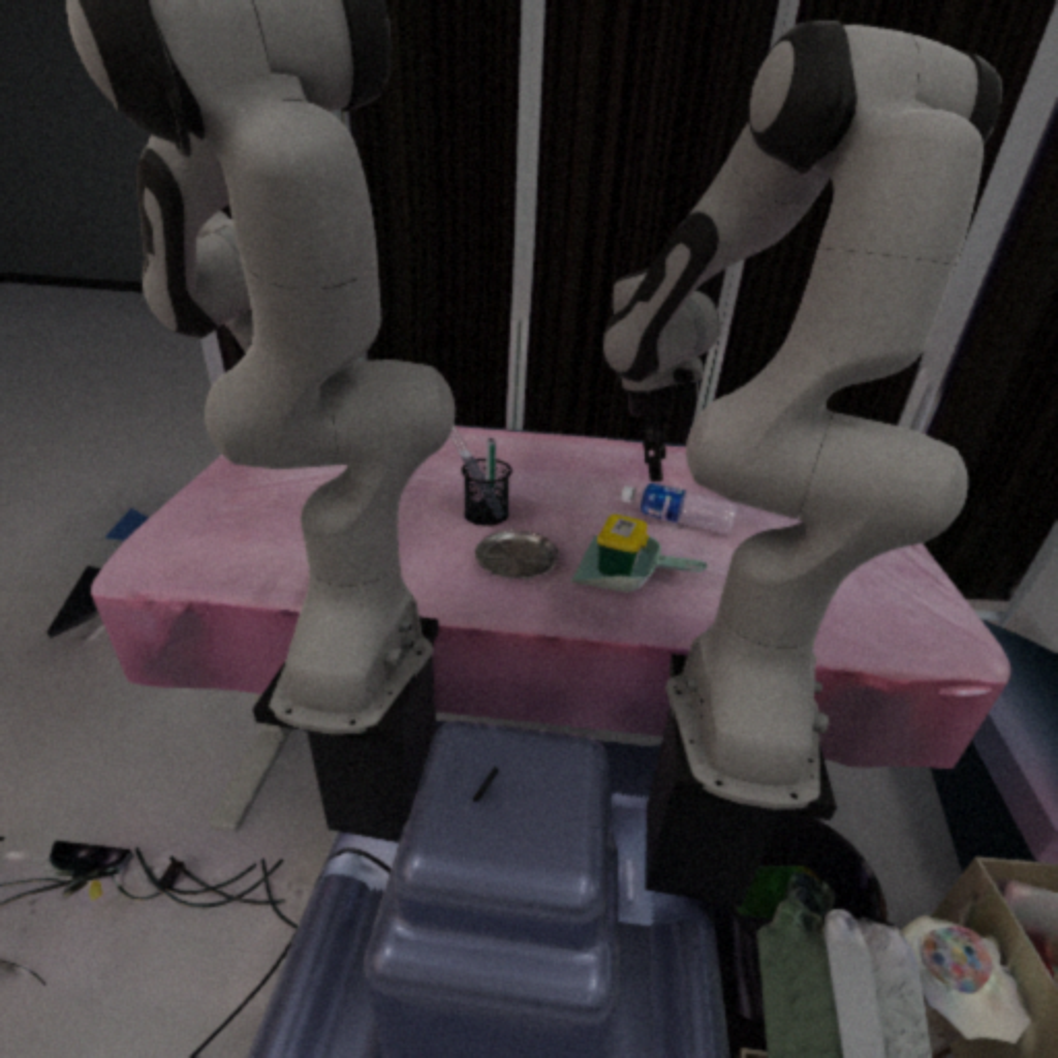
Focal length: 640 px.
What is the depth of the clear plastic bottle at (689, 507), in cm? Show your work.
Physical size ≈ 19.1 cm
Edges: (632, 495), (735, 518)
Apparent size = √((735 - 632)² + (518 - 495)²) = 106 px
Distance from the camera = focal length · physical size / apparent size = 640 · 19.1 / 106 = 115.3 cm
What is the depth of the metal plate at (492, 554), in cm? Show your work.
Physical size ≈ 13.9 cm
Edges: (475, 554), (557, 554)
Apparent size = 557 - 475 = 82 px
Distance from the camera = focal length · physical size / apparent size = 640 · 13.9 / 82 = 108.5 cm
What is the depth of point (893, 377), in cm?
149.0
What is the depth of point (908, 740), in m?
0.957
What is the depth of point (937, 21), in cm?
119.1
